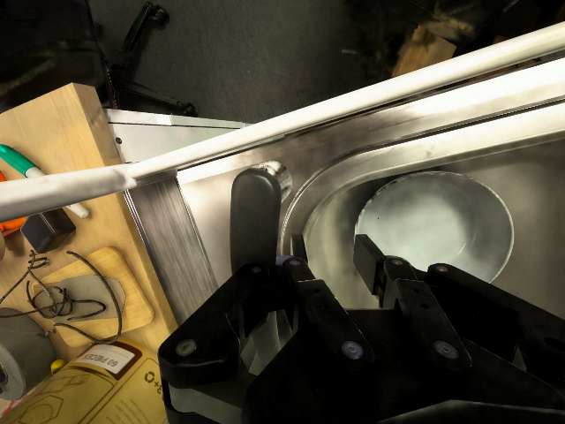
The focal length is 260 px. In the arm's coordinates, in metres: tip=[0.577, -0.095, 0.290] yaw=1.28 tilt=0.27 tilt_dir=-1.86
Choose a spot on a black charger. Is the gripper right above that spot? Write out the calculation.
Black charger: at (45, 234)
Going straight down, the gripper lands at: (339, 187)
Offset right in the image: about -0.344 m
Offset up in the image: about -0.049 m
Image right, in the arm's axes = (cos(yaw), sin(yaw)) = (cos(1.28), sin(1.28)) = (0.287, 0.958)
Image up, in the arm's axes = (-sin(yaw), cos(yaw)) = (-0.958, 0.287)
Move = offset right * image right + offset up * image up = -0.344 * (0.287, 0.958) + (-0.049) * (-0.958, 0.287) = (-0.052, -0.344) m
Goal = tip + move = (0.577, -0.095) + (-0.052, -0.344) = (0.525, -0.439) m
Distance to move = sqrt((-0.052)^2 + (-0.344)^2) = 0.348 m
Lined up (within 0.02 m)? 0.348 >= 0.02, so no
